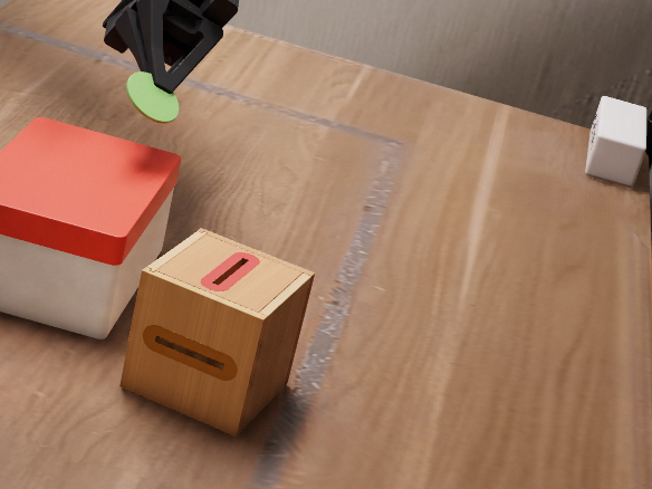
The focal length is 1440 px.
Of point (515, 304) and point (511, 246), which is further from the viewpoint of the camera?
point (511, 246)

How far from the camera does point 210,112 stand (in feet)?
4.558

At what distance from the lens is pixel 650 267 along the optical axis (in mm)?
1293

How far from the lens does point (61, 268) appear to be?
3.126 feet

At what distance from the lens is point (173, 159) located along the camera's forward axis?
106.7 centimetres

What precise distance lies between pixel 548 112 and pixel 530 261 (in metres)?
1.639

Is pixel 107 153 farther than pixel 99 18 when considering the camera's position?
No

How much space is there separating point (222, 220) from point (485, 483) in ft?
1.195

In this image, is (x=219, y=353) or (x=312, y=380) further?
(x=312, y=380)

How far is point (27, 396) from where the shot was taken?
2.932 feet

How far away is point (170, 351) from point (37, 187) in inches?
6.36

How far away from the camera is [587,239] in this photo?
1318mm

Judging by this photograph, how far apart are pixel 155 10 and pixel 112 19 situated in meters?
0.066

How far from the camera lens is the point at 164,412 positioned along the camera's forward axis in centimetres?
91.2

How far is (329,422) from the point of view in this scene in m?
0.945

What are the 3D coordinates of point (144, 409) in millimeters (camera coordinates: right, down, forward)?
(-115, 104, 911)

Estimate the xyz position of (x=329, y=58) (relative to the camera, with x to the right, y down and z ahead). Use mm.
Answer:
(4, -209, 1616)
